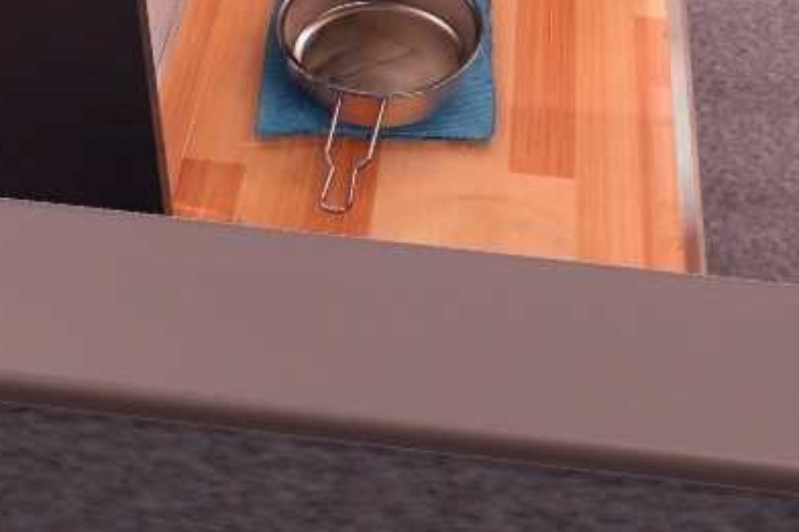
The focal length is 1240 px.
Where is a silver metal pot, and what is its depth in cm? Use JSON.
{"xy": [404, 41], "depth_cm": 61.9}
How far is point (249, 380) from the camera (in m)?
0.231
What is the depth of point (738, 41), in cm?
141.7
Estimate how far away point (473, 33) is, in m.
0.593
